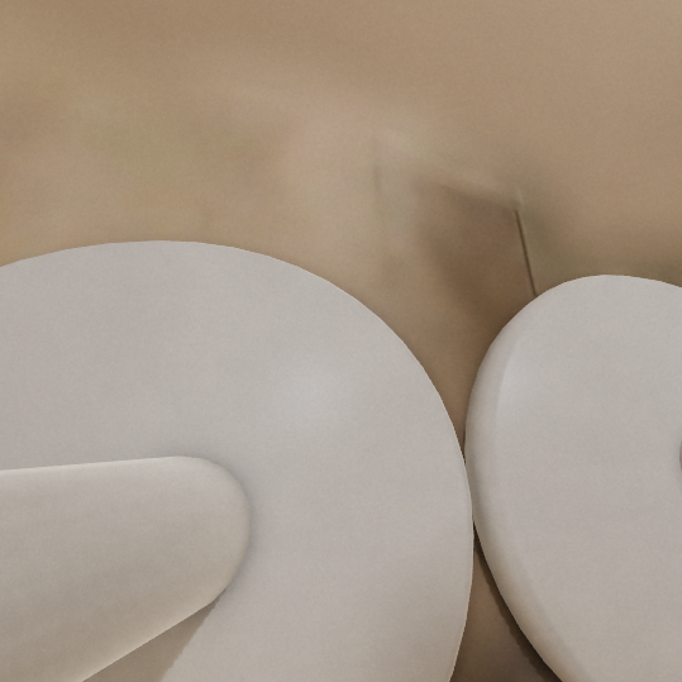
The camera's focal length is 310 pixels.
> How far into the scene is the spot at (645, 204), counting from the camera? Round it. Use a full sentence.
Measured from the camera, the spot at (645, 204) is 35cm away.
> How far into the scene is the spot at (429, 572), counting from the camera? Round it. Use a full sentence.
Measured from the camera, the spot at (429, 572) is 15cm away.
> How far into the scene is the spot at (380, 362), counting from the camera? Round it. Use a full sentence.
Measured from the camera, the spot at (380, 362) is 21cm away.
> How far into the scene is the spot at (367, 329), counting from the camera? Round it. Use a full sentence.
Measured from the camera, the spot at (367, 329) is 22cm away.
> How far into the scene is the spot at (392, 299), counting from the camera? Round it. Use a full sentence.
Measured from the camera, the spot at (392, 299) is 27cm away.
